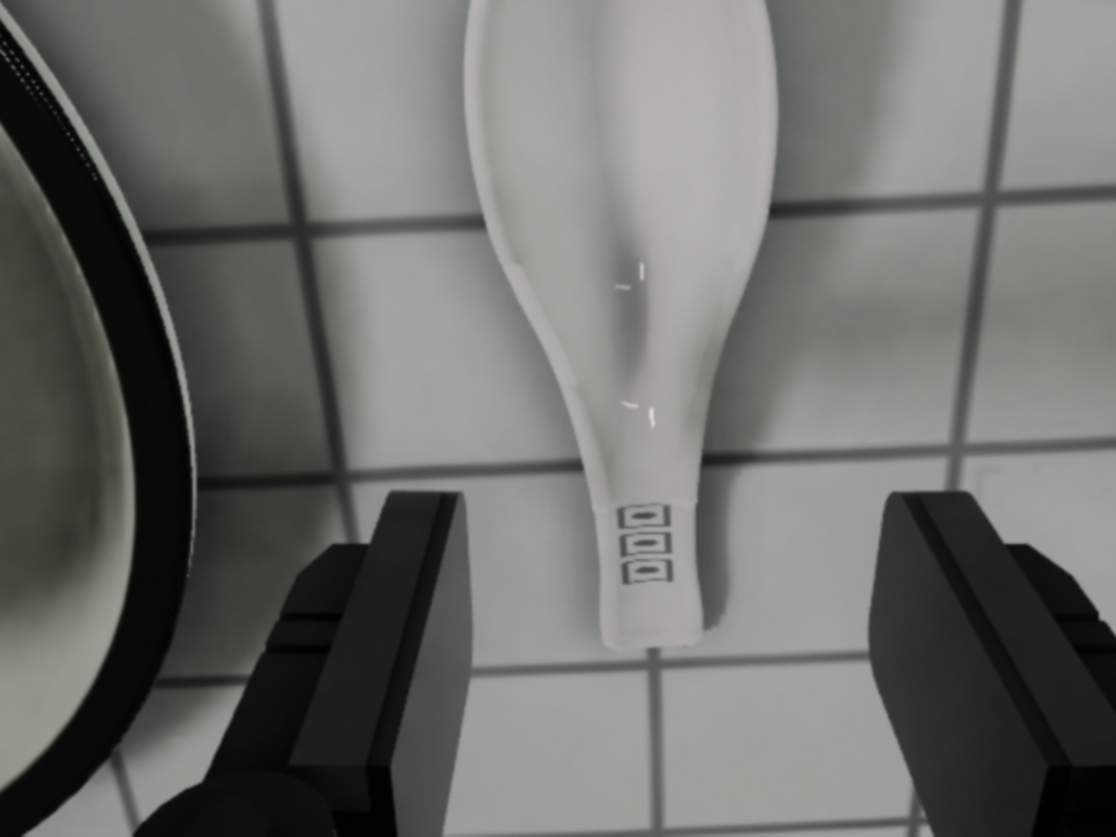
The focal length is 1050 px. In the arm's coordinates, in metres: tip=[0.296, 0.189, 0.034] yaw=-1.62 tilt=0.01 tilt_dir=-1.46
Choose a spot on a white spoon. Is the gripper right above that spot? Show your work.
White spoon: at (600, 103)
Where the gripper would land: (648, 383)
Gap right in the image ≈ -0.007 m
Gap up in the image ≈ 0.037 m
Image right, in the arm's axes = (cos(yaw), sin(yaw)) = (cos(-1.62), sin(-1.62)) = (-0.049, -0.999)
Image up, in the arm's axes = (-sin(yaw), cos(yaw)) = (0.999, -0.049)
Move = gap right × image right + gap up × image up = -0.007 × (-0.049, -0.999) + 0.037 × (0.999, -0.049) = (0.037, 0.005) m
New position = tip + move = (0.296, 0.189) + (0.037, 0.005) = (0.333, 0.194) m
Length of the move = √(0.037² + 0.005²) = 0.037 m
Lined up (within 0.02 m)? 0.037 ≥ 0.02, so no
